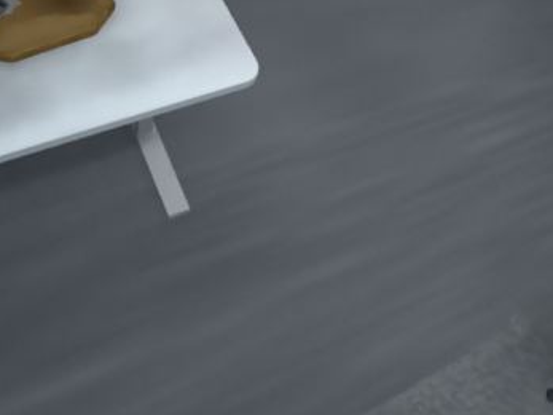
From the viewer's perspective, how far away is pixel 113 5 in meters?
1.368

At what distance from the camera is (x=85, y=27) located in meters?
1.336

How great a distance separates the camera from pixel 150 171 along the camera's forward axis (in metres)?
2.002

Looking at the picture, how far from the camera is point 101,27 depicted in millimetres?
1354

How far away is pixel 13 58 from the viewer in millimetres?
1297

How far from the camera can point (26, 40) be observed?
4.257 feet

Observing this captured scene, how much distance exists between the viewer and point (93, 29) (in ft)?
4.388
